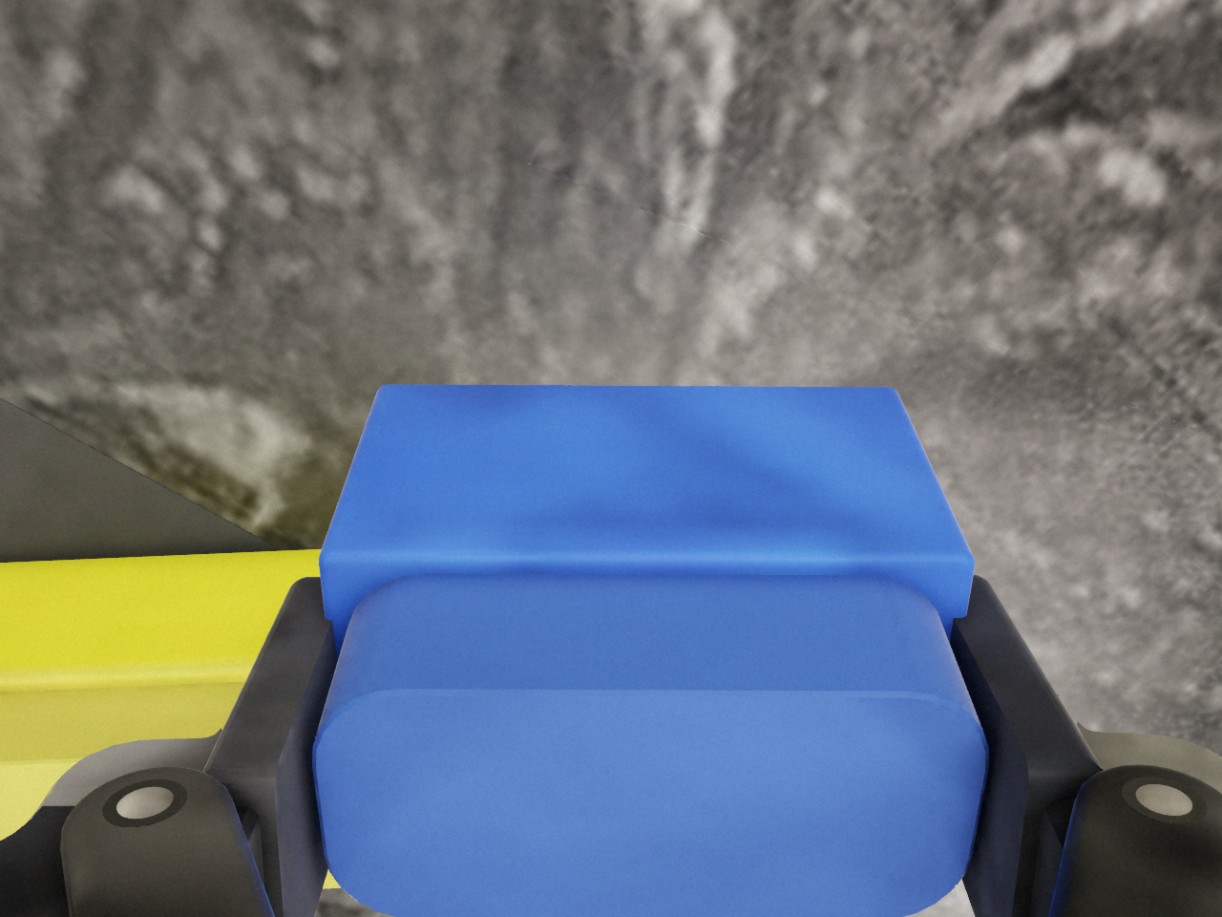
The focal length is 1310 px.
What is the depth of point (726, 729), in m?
0.111
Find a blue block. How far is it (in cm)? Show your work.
Location: (720, 659)
Endpoints: (336, 650), (951, 650)
Apparent span = 951 - 336 = 615 px
Actual span ≈ 5.5 cm
Depth = focal length · actual span / apparent span = 1310 · 5.5 / 615 = 11.7 cm
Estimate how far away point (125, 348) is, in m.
0.222
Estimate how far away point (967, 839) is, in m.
0.117
